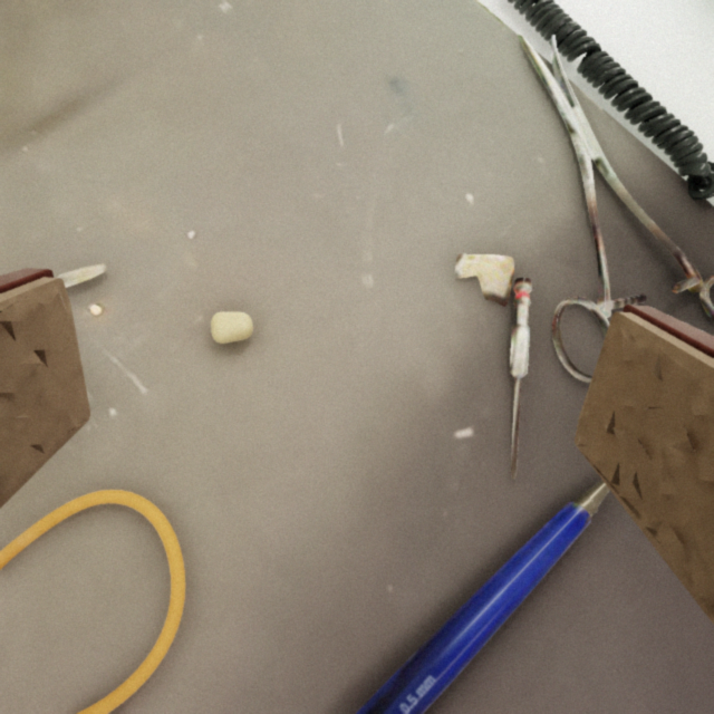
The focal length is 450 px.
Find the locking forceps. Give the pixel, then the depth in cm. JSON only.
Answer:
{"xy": [568, 97], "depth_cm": 16.5}

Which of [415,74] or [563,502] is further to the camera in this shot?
[415,74]

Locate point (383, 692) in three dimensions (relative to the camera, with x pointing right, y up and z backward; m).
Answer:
(0.006, -0.077, -0.103)

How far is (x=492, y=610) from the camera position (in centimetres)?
10.9

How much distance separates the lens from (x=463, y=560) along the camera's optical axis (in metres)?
0.12

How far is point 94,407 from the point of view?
11.6cm

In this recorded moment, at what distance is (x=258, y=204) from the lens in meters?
0.14

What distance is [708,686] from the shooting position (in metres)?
0.12

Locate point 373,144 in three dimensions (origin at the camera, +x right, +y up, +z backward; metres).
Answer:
(0.005, 0.071, -0.151)

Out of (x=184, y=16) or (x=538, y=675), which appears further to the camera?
(x=184, y=16)

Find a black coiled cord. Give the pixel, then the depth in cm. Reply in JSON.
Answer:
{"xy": [684, 158], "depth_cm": 16.6}

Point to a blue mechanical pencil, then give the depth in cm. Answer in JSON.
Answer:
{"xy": [547, 547], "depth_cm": 11.6}

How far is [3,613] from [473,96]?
20.5cm

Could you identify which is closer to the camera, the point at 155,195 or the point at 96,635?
the point at 96,635

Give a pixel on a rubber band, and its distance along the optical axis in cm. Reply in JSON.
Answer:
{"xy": [147, 668], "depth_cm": 10.0}

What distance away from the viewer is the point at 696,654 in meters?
0.12

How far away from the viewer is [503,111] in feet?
0.54

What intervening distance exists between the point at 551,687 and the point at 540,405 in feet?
0.24

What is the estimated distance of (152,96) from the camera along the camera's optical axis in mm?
144

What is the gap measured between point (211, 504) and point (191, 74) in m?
0.14

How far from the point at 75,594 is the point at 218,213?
0.10 metres
